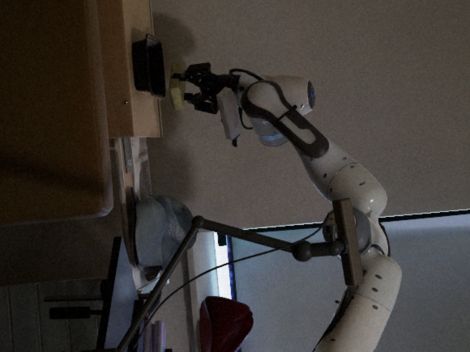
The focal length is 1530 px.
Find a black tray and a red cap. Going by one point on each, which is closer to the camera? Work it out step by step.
Black tray: at (146, 50), depth ≈ 358.4 cm
Red cap: at (229, 322), depth ≈ 400.2 cm
Depths: 358.4 < 400.2
Answer: black tray
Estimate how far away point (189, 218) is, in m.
3.681
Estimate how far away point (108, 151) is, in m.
3.402
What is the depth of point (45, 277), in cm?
402.6
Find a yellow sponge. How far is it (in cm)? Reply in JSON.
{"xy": [175, 89], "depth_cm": 369.3}
